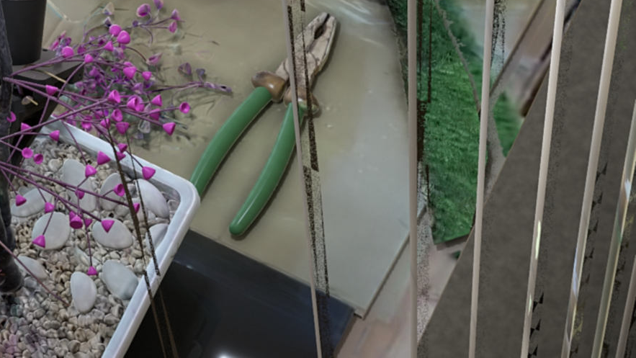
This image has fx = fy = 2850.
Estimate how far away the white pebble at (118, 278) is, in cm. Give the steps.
True size ≈ 1.9 cm
Edge pixels: (110, 291), (126, 267)
Size in the image = sqrt((126 - 110)^2 + (291 - 267)^2) = 29 px
Depth = focal length * true size / size in the image = 2850 * 1.9 / 29 = 186.7 cm
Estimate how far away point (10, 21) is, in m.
1.85
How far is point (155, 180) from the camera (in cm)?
194.4
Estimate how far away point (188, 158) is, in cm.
208.6
